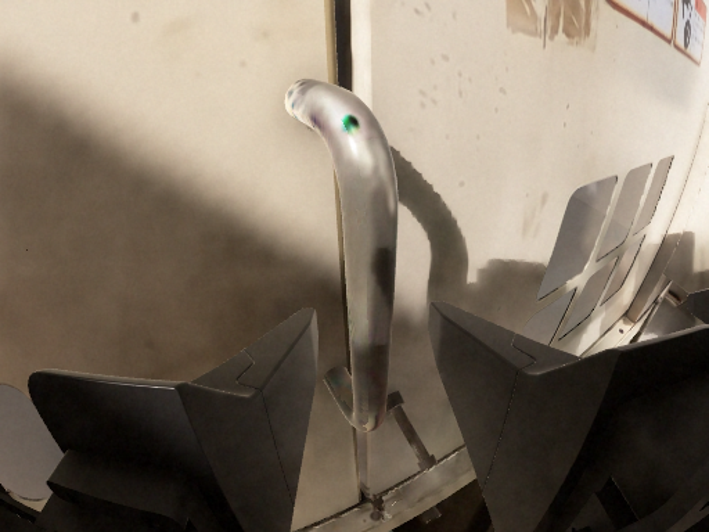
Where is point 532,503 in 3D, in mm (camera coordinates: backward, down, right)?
(-48, 43, 32)

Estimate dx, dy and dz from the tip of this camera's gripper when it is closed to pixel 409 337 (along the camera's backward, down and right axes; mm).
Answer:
(-64, 18, 21)

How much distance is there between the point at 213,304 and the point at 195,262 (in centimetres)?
1.7

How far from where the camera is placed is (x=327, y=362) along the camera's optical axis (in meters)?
0.15

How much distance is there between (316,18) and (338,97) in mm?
30

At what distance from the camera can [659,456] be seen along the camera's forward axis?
0.086 feet

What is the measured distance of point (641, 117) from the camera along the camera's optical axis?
18.2 cm

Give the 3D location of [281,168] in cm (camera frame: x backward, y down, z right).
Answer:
(-9.4, -2.7, -2.0)

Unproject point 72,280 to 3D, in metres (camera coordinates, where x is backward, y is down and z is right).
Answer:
(-0.078, 0.004, -0.080)

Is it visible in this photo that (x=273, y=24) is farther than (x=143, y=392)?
Yes

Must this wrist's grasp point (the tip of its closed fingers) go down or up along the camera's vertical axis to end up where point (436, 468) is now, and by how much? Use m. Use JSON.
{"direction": "down", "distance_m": 0.218}

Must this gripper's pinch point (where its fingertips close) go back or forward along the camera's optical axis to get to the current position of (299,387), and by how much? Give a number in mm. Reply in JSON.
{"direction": "back", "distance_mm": 29}

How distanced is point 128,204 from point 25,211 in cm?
3.0

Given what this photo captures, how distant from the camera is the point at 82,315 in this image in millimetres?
85

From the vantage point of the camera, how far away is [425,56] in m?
0.09

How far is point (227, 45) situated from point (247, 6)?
0.42 inches

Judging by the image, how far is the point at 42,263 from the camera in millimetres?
71

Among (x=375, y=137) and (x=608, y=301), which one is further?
(x=608, y=301)

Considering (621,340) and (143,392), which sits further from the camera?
(621,340)

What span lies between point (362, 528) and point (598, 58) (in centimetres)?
43.9

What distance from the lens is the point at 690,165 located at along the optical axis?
337mm

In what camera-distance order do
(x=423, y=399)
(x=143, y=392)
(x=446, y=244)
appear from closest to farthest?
(x=143, y=392) < (x=446, y=244) < (x=423, y=399)

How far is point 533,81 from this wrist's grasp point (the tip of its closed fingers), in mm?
115

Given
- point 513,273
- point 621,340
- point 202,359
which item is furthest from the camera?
point 621,340

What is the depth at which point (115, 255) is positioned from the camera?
82mm

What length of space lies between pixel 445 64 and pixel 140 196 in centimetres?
9.7

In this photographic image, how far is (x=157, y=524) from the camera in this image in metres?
0.03
